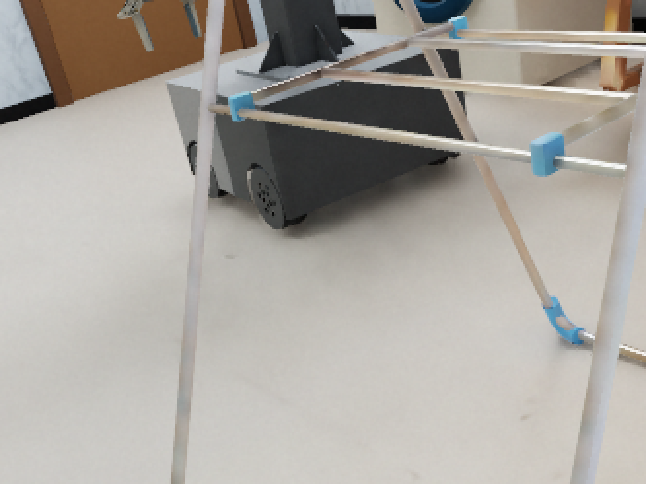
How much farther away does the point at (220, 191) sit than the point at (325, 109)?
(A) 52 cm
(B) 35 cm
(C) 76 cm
(B) 35 cm
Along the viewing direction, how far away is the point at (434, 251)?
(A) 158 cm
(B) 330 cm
(A) 158 cm
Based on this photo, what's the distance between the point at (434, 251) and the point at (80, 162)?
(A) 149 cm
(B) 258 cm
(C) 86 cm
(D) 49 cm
(A) 149 cm
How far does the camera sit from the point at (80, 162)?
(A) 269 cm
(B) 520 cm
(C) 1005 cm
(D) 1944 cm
(A) 269 cm
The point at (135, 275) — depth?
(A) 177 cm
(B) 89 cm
(A) 177 cm
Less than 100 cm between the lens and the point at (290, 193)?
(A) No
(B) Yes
(A) No
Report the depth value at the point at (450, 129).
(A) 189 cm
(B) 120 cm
(A) 189 cm
